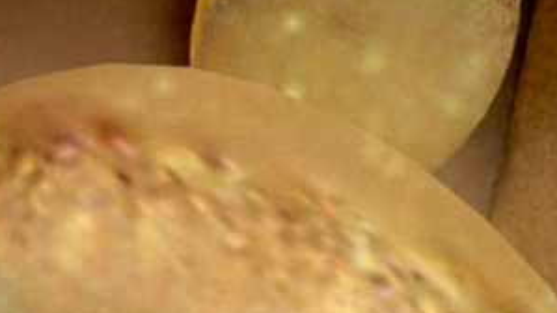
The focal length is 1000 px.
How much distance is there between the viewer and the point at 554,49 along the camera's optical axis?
0.581 feet

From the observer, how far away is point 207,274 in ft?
0.147

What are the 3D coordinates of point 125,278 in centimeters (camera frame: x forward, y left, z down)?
(4.4, 0.7, 0.5)

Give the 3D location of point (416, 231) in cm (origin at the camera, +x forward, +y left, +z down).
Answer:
(5.0, -0.7, 0.4)

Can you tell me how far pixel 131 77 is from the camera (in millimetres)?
55

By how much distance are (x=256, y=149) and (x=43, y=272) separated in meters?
0.013

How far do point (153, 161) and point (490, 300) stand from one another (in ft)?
0.059

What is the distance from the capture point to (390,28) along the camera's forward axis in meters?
0.139

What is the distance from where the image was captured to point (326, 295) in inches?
1.79

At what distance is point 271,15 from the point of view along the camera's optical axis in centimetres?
14.1

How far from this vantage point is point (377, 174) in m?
0.053

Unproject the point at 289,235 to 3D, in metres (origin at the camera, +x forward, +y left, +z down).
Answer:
(0.047, -0.001, 0.004)

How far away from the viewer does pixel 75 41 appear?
0.563 feet

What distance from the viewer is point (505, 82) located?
0.618ft
